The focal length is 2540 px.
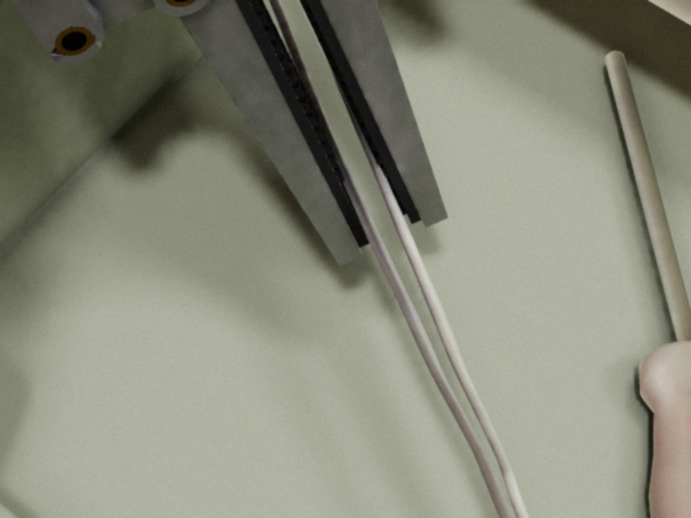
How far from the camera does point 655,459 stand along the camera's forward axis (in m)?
0.464

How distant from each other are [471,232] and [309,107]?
0.091 meters

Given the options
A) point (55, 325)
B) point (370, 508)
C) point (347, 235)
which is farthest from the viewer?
point (55, 325)

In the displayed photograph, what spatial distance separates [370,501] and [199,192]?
0.267 feet

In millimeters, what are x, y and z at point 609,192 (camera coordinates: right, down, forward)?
(53, -13, 511)

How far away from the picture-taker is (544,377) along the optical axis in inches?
19.36

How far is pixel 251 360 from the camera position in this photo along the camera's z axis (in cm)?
50.4

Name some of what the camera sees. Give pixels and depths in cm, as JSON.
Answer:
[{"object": "long metal tweezers", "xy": [503, 510], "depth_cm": 41.4}]

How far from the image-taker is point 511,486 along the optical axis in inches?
16.35

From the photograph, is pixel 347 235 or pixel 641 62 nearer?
pixel 347 235

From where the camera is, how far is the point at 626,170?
0.513m

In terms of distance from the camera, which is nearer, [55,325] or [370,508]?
[370,508]

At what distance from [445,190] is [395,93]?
92 mm

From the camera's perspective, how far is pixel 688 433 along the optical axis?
18.17 inches

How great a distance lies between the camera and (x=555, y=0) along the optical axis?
0.537 metres

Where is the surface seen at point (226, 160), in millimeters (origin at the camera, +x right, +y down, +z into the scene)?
(-25, -21, 529)

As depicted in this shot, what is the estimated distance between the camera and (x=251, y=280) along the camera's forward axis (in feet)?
1.685

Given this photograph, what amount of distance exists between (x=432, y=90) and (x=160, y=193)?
2.38 inches
